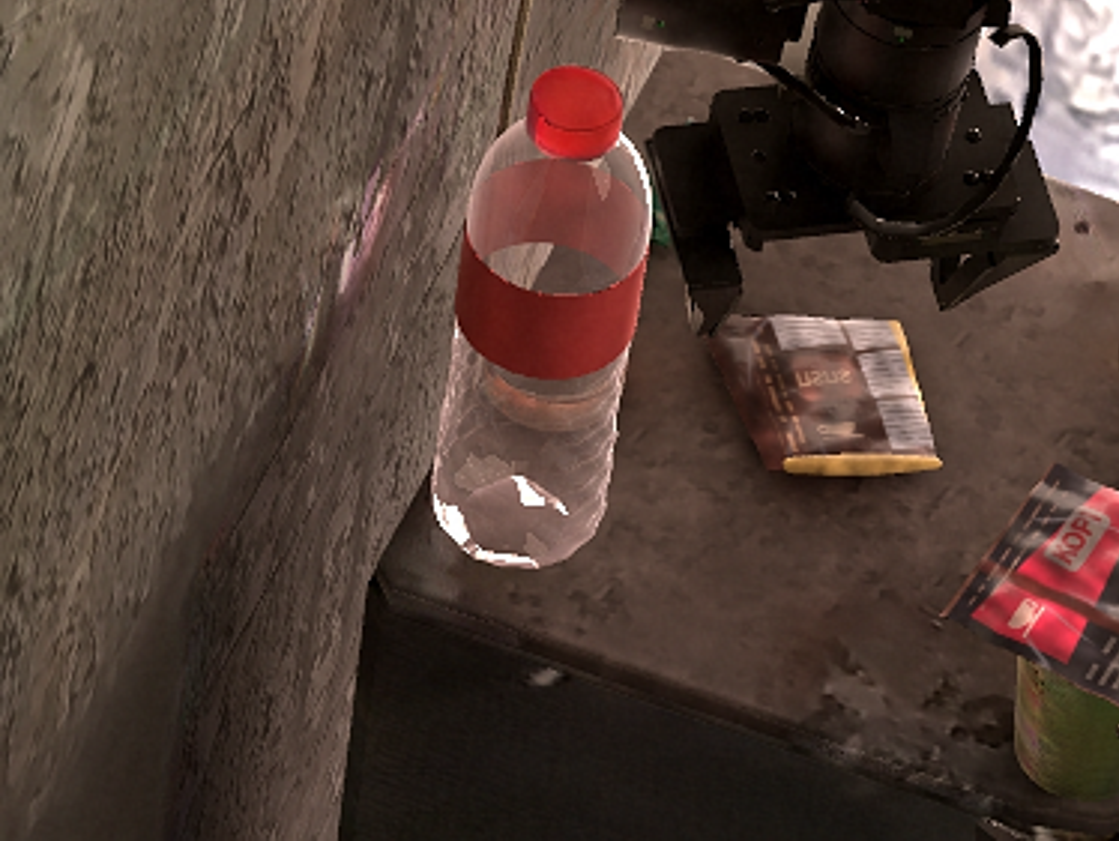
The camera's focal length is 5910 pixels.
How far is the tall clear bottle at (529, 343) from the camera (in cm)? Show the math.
Actual size ≈ 6.1 cm
Endpoints: (455, 332), (625, 359)
Size in pixels = √((625 - 455)² + (359 - 332)²) = 172 px
Distance from the camera = focal length × actual size / size in pixels = 5910 × 6.1 / 172 = 209.6 cm
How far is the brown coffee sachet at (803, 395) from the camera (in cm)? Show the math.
Actual size ≈ 7.3 cm
Endpoints: (730, 395), (920, 395)
Size in pixels = 920 - 730 = 190 px
Distance from the camera = focal length × actual size / size in pixels = 5910 × 7.3 / 190 = 227.1 cm
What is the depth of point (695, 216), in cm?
213.1
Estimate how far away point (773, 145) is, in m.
2.130
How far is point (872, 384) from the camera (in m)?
2.244
